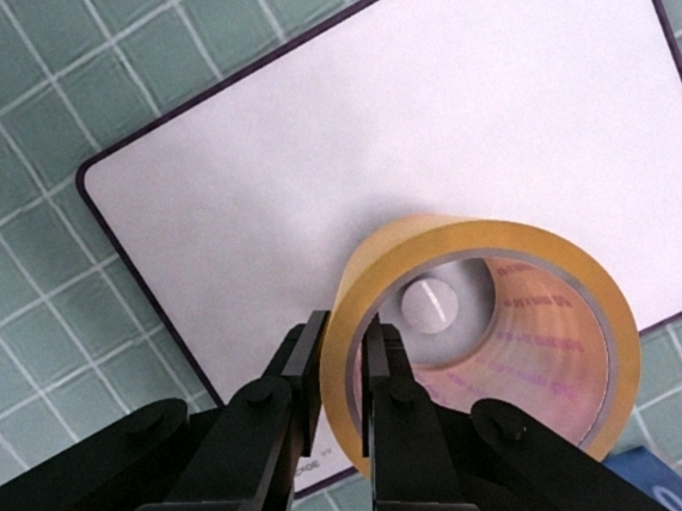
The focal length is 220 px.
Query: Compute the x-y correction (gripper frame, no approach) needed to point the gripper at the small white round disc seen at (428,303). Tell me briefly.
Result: Shift it 3.9 centimetres to the right and 0.3 centimetres up.
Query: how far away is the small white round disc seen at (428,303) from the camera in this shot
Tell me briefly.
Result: It's roughly 11.1 centimetres from the lens.
